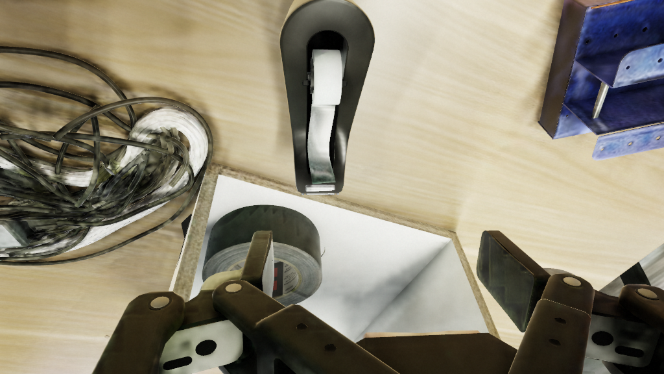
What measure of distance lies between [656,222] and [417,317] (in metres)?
0.342

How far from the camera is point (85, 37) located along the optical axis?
11.82 inches

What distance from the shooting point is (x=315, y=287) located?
0.431 metres

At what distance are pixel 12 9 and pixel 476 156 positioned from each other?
1.387ft

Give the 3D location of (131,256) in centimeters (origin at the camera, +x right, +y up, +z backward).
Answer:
(-24.9, -8.6, -47.5)

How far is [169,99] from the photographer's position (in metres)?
0.321

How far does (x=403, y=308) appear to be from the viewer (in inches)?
20.70

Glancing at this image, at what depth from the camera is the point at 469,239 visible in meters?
0.501

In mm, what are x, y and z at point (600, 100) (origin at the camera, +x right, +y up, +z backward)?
(211, 68, -301)

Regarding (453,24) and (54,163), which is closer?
(453,24)

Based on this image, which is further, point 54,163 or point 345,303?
point 345,303

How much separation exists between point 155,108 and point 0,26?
119 mm

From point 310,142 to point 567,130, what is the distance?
24.0 centimetres

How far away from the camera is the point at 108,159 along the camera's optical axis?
1.180 feet

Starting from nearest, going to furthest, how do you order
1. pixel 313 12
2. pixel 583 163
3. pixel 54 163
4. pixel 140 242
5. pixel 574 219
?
pixel 313 12, pixel 54 163, pixel 583 163, pixel 140 242, pixel 574 219

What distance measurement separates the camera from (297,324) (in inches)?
3.42

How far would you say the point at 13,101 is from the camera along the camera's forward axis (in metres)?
0.331
